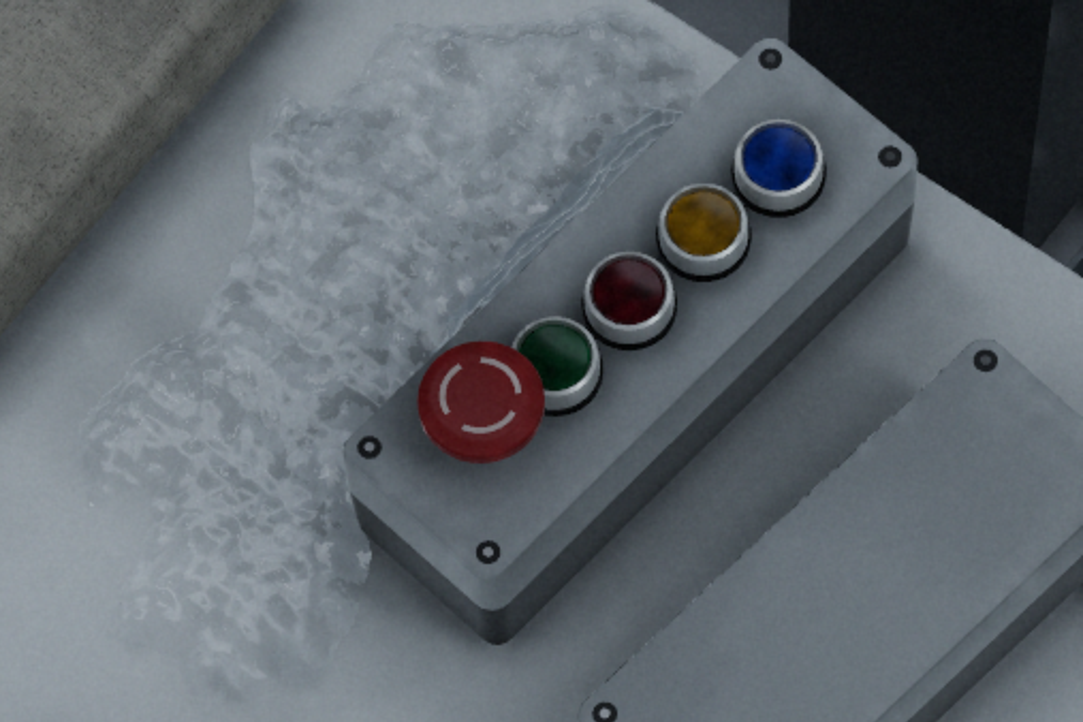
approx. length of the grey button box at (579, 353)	0.2 m
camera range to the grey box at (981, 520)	1.5 m
